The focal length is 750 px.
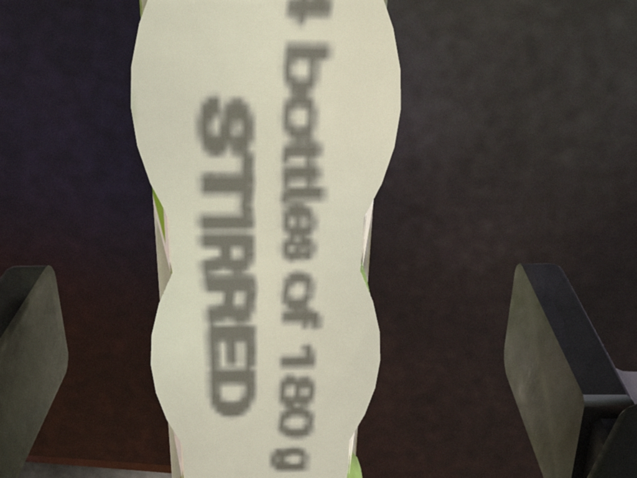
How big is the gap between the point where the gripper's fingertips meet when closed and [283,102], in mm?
41

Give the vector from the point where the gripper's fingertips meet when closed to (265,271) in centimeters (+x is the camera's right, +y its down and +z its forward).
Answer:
(-0.7, -0.2, 3.4)

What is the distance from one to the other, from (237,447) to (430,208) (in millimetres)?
122

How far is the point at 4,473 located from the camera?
10.4 centimetres

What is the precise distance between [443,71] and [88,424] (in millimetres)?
205

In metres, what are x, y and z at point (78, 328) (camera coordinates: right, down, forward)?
(-0.095, 0.035, 0.298)

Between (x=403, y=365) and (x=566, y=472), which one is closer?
(x=566, y=472)

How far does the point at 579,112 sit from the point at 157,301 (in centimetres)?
17.1

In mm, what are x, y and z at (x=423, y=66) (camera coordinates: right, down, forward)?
(35, -58, 254)

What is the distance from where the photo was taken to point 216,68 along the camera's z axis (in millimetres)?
151

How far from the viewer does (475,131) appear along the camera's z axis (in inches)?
10.39

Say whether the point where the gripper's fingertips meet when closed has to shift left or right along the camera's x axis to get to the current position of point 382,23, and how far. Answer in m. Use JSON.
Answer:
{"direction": "right", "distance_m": 0.018}

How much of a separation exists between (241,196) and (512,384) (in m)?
0.070

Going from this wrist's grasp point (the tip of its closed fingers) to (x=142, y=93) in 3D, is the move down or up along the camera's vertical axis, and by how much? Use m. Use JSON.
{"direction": "up", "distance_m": 0.039}

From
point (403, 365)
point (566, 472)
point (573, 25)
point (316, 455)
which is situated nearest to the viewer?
point (566, 472)

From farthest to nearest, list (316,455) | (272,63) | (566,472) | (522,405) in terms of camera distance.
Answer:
(316,455)
(272,63)
(522,405)
(566,472)

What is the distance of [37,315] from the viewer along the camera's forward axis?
118 millimetres

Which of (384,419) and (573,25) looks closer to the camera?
(573,25)

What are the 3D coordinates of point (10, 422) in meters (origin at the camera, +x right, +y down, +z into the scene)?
(-0.044, 0.026, 0.107)

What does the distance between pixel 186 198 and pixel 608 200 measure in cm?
17.6

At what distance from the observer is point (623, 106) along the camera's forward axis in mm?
260

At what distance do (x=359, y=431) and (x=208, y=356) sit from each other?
0.156 m

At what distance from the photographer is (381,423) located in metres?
0.320

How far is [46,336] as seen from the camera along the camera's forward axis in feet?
0.401

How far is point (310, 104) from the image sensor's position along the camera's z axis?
156 millimetres

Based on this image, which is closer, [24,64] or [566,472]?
[566,472]

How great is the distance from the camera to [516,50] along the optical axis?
25.2 cm
